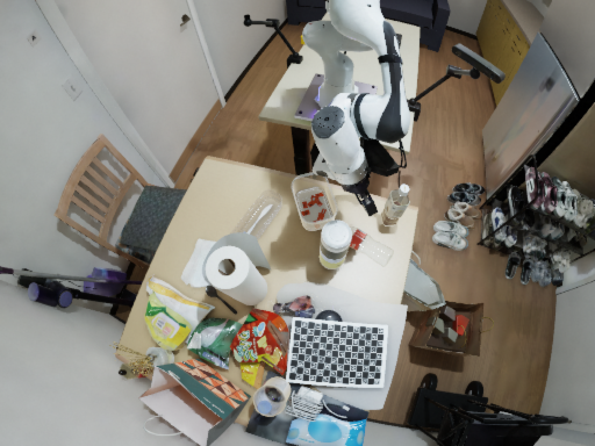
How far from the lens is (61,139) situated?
0.968 meters

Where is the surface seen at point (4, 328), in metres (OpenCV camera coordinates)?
(-0.851, 0.305, 0.460)

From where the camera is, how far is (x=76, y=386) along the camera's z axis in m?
0.479

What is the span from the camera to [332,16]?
0.472m

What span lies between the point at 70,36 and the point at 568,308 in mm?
3298

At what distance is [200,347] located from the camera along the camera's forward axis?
783mm

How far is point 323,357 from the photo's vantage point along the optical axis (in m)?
0.773

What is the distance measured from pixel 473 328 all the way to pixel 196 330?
1378mm

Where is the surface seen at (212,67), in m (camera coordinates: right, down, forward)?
(-0.681, -1.236, 1.956)

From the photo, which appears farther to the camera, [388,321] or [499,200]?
[499,200]

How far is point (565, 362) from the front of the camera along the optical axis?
3.641ft

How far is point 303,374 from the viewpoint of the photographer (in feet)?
2.465

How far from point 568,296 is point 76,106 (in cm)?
320.3

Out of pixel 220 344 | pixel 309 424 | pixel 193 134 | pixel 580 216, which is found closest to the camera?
pixel 309 424

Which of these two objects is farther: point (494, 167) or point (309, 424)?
point (494, 167)

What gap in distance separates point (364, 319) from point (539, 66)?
1.812m

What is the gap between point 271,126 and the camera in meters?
2.200
